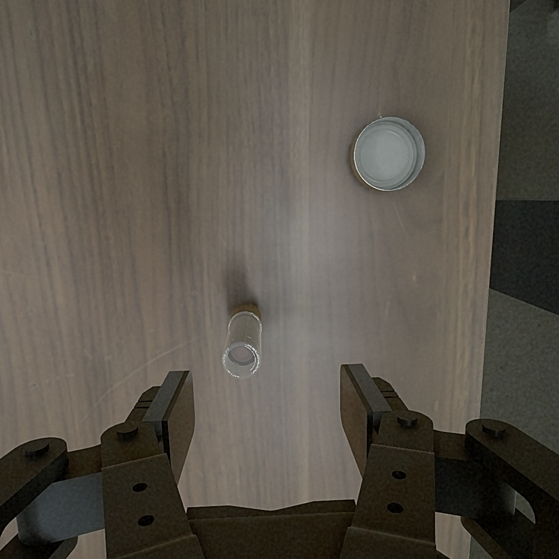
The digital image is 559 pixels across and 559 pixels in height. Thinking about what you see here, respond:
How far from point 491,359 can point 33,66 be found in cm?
124.0

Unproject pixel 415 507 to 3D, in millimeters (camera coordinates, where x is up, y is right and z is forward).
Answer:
(-36, 22, 72)

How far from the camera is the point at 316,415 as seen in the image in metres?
0.282

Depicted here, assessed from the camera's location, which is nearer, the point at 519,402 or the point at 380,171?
the point at 380,171

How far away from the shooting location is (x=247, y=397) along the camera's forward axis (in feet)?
0.912

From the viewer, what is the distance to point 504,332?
1.203 meters

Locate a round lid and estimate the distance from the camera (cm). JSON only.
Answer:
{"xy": [373, 155], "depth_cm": 25.4}

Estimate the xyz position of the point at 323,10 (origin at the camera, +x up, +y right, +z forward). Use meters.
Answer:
(0.143, 0.024, 0.242)

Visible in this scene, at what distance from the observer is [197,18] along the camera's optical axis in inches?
9.43

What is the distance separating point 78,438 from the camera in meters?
0.278

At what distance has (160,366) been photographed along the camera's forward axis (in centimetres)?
27.2

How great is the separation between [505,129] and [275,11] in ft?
3.460

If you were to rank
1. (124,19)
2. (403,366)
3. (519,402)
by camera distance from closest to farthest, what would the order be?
(124,19), (403,366), (519,402)

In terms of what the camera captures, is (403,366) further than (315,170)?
Yes

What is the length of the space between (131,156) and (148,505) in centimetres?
21.3

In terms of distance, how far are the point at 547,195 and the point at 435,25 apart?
107.6 centimetres

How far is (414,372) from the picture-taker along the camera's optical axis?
0.280 meters

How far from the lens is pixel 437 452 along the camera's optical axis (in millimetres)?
105
